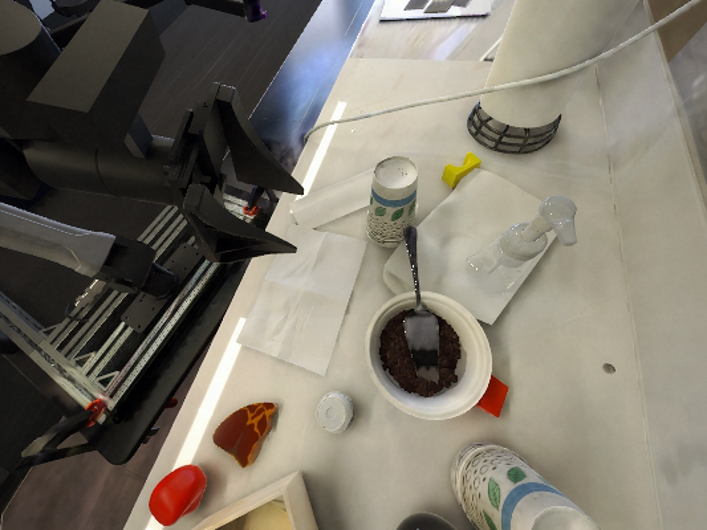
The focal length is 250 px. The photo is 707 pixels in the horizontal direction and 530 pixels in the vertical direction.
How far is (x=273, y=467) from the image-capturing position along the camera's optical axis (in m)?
0.33

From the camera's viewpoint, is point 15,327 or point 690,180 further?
point 15,327

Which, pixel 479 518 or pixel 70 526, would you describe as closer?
pixel 479 518

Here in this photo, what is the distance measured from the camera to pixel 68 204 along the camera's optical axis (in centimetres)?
69.2

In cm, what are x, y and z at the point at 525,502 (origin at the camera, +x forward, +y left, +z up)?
(20.8, -13.4, -18.7)

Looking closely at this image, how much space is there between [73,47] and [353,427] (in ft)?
1.41

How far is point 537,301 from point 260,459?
1.511ft

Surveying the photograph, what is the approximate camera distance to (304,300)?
412mm

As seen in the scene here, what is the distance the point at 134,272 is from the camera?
39.8 cm

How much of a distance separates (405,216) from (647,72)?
500mm

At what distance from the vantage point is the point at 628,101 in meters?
0.49

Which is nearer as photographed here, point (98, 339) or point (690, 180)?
point (690, 180)

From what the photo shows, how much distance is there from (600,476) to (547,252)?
0.29 metres

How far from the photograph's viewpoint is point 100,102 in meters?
0.12

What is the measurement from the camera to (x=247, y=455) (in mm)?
327

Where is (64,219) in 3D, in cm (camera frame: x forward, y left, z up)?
(66.9, 83.3, 13.1)

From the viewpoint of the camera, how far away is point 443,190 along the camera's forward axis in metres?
0.50
